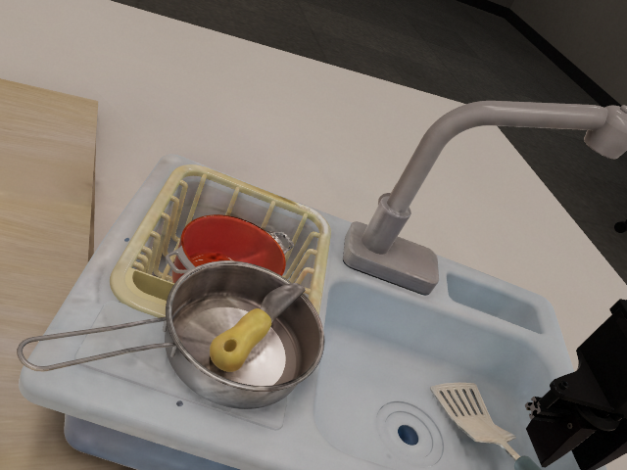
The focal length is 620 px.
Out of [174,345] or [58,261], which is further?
[58,261]

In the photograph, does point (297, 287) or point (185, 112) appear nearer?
point (297, 287)

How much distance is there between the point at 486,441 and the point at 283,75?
0.72m

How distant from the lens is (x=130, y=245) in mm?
428

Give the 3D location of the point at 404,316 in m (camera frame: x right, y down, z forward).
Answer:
(0.077, 0.070, 0.529)

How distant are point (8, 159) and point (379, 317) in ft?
1.25

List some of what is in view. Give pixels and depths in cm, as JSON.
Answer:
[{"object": "metal pot", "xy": [269, 382], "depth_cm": 38.5}, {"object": "yellow drying rack", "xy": [151, 292], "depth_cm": 42.3}, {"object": "spatula", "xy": [491, 434], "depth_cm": 48.5}, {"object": "yellow handled knife", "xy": [225, 352], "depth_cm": 36.4}]

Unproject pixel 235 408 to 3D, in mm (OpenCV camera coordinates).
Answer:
(-46, 102, 363)

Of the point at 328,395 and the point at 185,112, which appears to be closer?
the point at 328,395

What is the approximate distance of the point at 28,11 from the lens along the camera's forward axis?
2.844ft

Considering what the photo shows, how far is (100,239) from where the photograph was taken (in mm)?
574

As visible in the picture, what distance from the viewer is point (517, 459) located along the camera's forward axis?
448 mm

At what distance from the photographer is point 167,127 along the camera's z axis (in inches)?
30.24

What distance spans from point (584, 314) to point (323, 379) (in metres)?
0.46

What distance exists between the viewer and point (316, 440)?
0.37m

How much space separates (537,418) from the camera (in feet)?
1.21

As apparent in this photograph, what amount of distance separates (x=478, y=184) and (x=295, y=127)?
12.35 inches

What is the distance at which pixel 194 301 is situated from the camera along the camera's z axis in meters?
0.41
